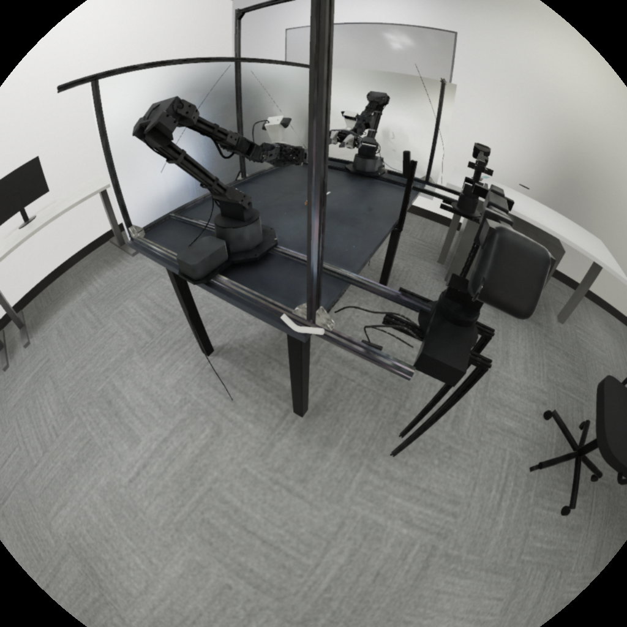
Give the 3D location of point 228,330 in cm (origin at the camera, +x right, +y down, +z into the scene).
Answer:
(-48.4, 9.6, 147.0)

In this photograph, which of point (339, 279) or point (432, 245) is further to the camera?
point (432, 245)

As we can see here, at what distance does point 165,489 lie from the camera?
2.767 ft

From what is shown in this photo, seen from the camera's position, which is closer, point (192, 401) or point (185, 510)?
point (185, 510)

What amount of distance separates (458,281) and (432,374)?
174mm

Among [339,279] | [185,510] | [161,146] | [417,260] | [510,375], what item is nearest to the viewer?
[161,146]

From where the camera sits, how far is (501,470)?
0.903 m

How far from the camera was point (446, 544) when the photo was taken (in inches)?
27.74

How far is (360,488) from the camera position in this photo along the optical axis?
0.913 meters

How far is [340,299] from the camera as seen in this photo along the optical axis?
5.476 ft

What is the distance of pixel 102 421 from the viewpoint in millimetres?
1003

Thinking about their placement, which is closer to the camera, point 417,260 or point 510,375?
point 510,375

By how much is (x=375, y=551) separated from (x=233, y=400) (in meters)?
0.920

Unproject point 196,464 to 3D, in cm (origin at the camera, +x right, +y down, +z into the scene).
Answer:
(-50.5, 65.1, 94.6)

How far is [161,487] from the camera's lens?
847 mm

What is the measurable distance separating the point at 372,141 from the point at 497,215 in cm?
110.2

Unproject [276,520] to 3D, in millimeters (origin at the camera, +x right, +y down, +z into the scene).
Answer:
(-144, 805, 815)

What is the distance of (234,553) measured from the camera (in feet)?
2.292

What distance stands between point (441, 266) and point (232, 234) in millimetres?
1857

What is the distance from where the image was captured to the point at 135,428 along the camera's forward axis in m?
1.016

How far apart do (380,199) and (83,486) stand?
193.2cm

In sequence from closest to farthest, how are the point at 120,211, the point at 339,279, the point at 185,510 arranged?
the point at 339,279 < the point at 120,211 < the point at 185,510

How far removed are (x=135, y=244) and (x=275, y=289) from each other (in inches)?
22.97
